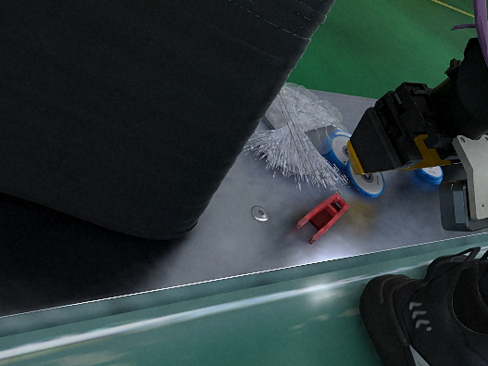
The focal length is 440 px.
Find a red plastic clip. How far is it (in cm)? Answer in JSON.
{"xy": [321, 217], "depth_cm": 39.5}
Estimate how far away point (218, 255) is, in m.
0.32
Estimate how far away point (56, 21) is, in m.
0.20
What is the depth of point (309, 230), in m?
0.38
